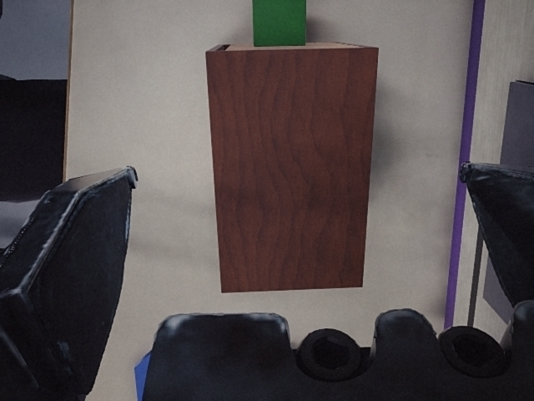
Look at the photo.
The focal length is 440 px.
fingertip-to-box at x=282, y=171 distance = 4 cm
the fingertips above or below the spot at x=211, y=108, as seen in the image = below
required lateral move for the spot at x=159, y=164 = left
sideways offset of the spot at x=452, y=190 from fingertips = right 9 cm
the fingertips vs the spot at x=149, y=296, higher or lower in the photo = higher
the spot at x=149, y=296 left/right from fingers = left 7 cm
